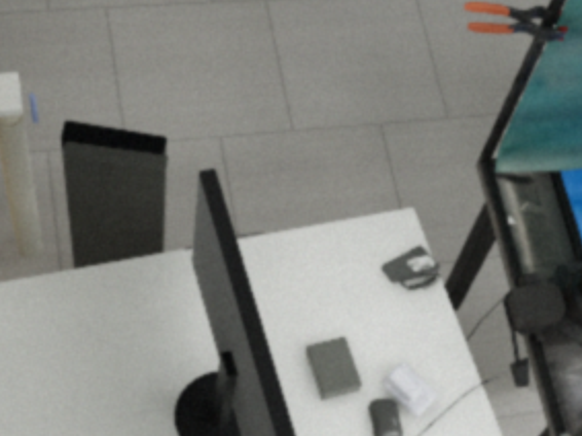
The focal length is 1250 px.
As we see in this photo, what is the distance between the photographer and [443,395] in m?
2.725

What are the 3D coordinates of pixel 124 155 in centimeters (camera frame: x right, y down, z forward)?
(-35.7, -13.4, 277.4)

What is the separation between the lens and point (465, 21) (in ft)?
13.622

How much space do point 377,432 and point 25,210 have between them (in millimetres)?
1206

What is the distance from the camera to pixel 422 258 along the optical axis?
9.431 feet

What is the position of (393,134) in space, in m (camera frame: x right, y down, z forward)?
(0.320, -0.259, 3.905)

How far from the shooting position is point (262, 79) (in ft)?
12.960

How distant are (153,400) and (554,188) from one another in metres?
1.084

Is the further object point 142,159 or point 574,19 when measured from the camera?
point 142,159

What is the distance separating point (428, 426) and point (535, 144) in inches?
28.78

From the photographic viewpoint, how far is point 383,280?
9.340ft

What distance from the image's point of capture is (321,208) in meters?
3.751

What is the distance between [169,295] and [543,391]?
85.3cm

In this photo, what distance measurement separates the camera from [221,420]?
8.508 ft

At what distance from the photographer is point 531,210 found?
2962mm

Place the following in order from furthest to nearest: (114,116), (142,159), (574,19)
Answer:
1. (114,116)
2. (142,159)
3. (574,19)

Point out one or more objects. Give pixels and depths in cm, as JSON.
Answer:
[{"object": "white stepped block", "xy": [416, 397], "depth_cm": 267.0}, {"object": "dark grey box", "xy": [336, 352], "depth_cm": 271.1}]
